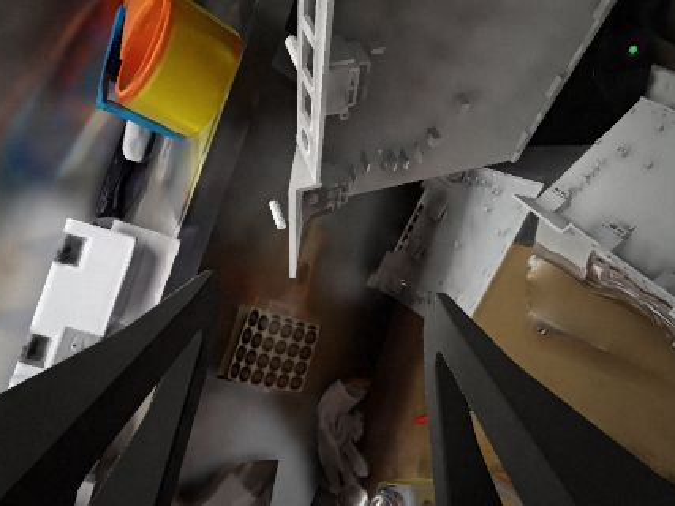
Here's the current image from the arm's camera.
[INFO] the spot at x=444, y=473 z-depth (centimeters): 9.3
[INFO] camera range to the grey work glove at x=343, y=453 (centimeters): 62.4
[INFO] est. distance the spot at x=70, y=258 to the spot at x=444, y=473 (centimeters): 27.4
[INFO] the spot at x=622, y=249 ↔ the yellow orange tape dispenser at x=168, y=86 distance (centimeters): 39.0
[INFO] Euclidean distance the spot at x=435, y=100 to the grey work glove at x=343, y=453 (centimeters): 55.9
